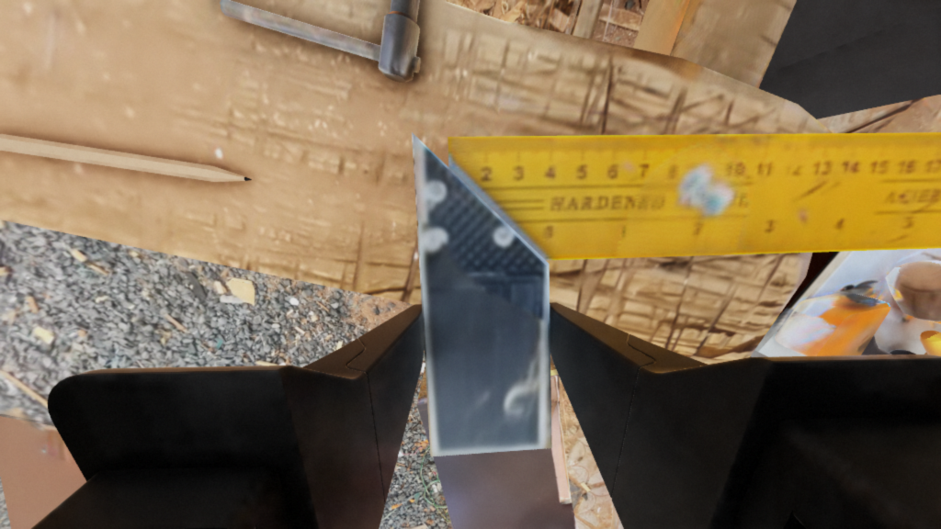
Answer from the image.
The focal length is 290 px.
**Is it an upward or downward move in the gripper's image to point at the wooden pencil at [161, 166]? Format: JSON**
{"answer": "up"}

**Horizontal alignment with the wooden pencil at [161, 166] requires moving which way, left or right? Format: JSON**
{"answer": "left"}

**Along the tool's pointing axis, how far past the tip is the wooden pencil at [161, 166], in cm? Format: JSON**
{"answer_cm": 5.4}

